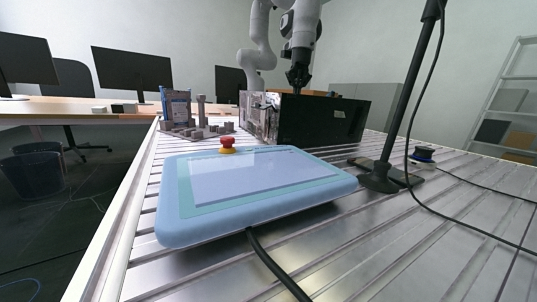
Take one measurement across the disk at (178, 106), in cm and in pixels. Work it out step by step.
Actual size ≈ 10.5 cm
Endpoints: (162, 107), (190, 106)
Size in pixels = √((190 - 162)² + (107 - 106)²) = 28 px
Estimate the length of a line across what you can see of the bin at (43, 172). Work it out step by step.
Actual size ≈ 39.7 cm
Endpoints: (29, 153), (36, 200)
Size in pixels = √((36 - 29)² + (200 - 153)²) = 48 px
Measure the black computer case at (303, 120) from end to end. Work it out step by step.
Actual size ≈ 54.6 cm
Endpoints: (238, 114), (364, 127)
Size in pixels = √((364 - 238)² + (127 - 114)²) = 127 px
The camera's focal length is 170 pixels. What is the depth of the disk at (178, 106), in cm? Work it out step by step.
Depth = focal length × actual size / size in pixels = 170 × 10.5 / 28 = 63.8 cm
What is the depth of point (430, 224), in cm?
25.1
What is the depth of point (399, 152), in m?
0.61
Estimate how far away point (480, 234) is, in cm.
24.0
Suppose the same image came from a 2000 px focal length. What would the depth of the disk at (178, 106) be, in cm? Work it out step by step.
Depth = focal length × actual size / size in pixels = 2000 × 10.5 / 28 = 750.0 cm
